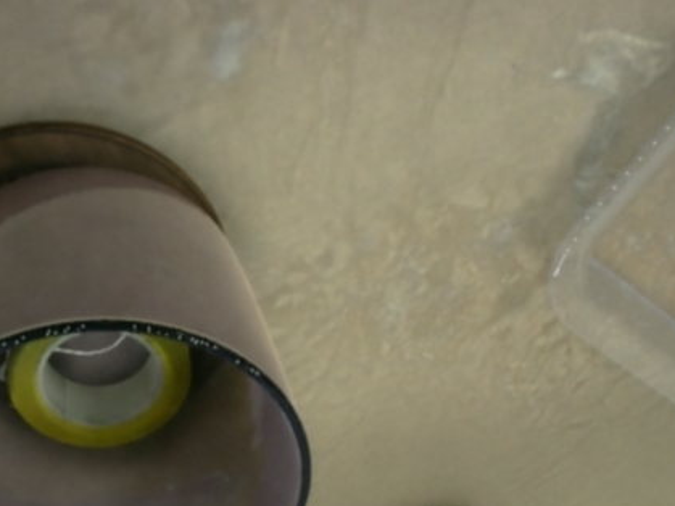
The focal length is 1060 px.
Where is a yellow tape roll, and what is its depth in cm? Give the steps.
Pixel: (84, 418)
Edge pixels: (9, 393), (188, 387)
Size in pixels = sqrt((188 - 9)^2 + (393 - 387)^2) = 179 px
Actual size: about 4.6 cm
Distance = focal length * actual size / size in pixels = 1060 * 4.6 / 179 = 27.2 cm
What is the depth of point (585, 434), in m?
0.391
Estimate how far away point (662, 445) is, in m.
0.407
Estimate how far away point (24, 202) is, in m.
0.252
